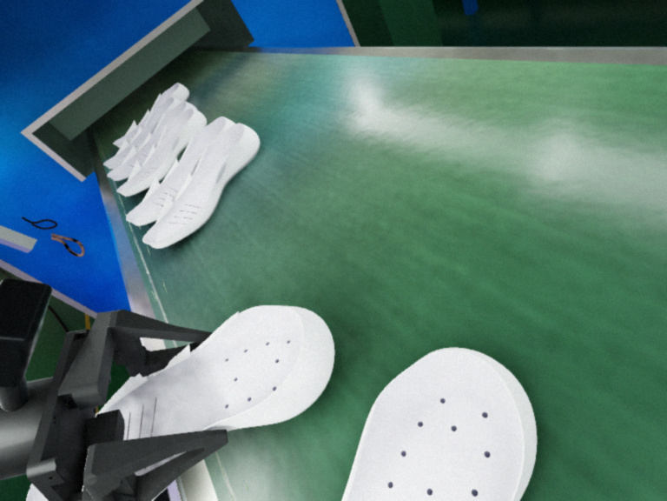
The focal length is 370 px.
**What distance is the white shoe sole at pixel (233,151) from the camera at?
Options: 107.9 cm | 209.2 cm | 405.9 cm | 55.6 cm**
55.6 cm

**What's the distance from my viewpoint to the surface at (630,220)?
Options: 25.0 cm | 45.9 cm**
25.0 cm

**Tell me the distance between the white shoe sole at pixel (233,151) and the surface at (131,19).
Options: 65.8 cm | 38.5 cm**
65.8 cm

